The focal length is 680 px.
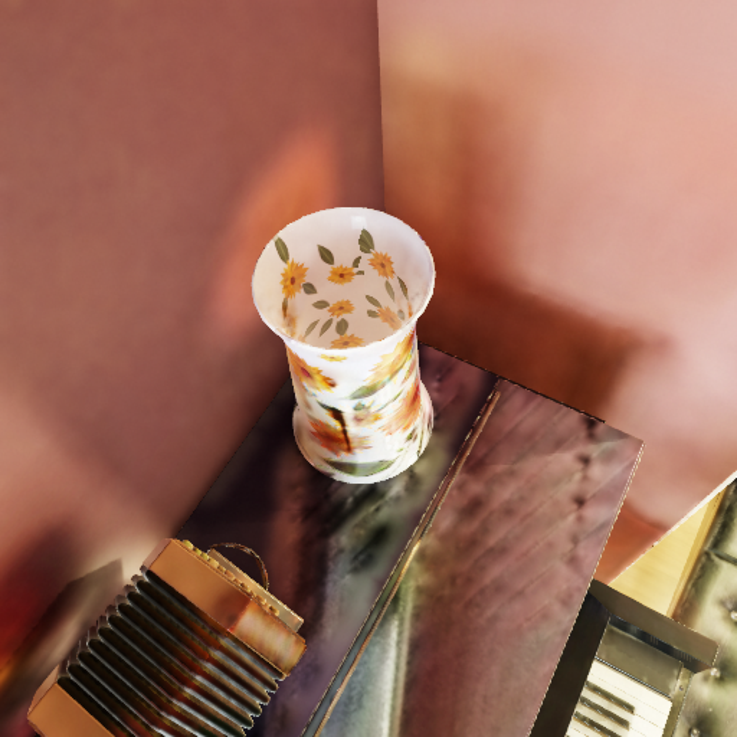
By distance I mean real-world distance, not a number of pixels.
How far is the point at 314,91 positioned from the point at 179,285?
0.773ft

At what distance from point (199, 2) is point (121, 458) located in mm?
388

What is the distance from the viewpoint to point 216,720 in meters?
0.57

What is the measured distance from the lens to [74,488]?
58.6 cm

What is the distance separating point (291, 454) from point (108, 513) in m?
0.23

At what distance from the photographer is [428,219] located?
93.1 cm

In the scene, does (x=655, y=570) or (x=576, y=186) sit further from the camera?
(x=655, y=570)

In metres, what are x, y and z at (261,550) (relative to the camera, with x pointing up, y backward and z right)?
(-0.202, -0.760, -0.119)

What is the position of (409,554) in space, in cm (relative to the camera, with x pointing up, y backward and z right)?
(-20.3, -74.7, 4.5)

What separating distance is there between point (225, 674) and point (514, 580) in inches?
12.49

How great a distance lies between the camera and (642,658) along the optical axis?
118.5cm

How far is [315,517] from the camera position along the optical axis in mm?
776

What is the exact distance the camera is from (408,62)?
29.13 inches

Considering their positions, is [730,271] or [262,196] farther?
[730,271]

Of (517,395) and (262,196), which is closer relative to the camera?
(262,196)

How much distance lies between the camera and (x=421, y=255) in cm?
61.3

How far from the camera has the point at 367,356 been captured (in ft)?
1.92
